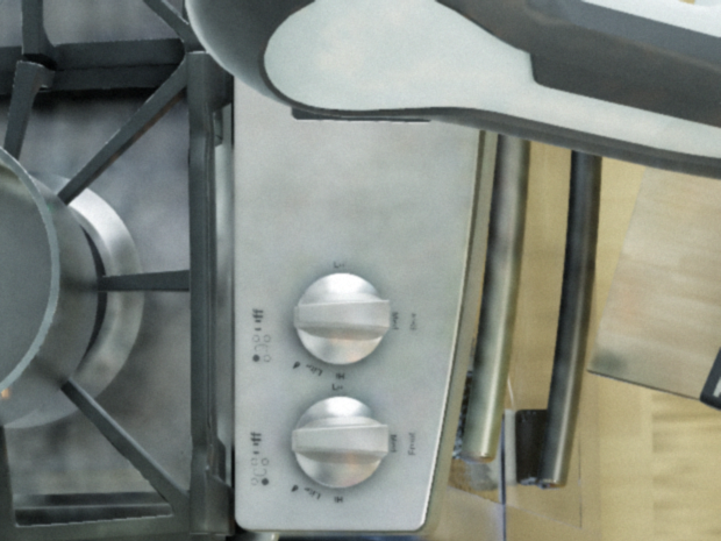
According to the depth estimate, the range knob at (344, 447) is 1.89 metres from the camera.
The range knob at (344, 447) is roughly 0.05 metres across.
